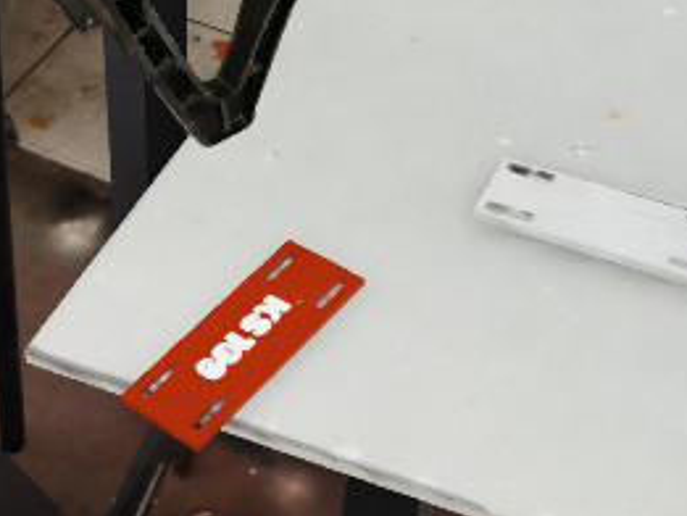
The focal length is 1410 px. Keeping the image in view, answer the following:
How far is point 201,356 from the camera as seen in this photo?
39.4 cm

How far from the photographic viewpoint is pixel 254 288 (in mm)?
412

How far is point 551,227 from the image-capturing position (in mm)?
423

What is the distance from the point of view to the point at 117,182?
1.14 metres

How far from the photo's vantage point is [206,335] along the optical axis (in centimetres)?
40.0

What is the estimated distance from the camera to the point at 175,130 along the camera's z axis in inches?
43.25

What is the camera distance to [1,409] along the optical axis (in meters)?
1.10

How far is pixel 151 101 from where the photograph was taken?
3.448 feet

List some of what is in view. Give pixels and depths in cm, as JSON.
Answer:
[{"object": "white slotted plate", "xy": [664, 243], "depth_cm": 41.7}]
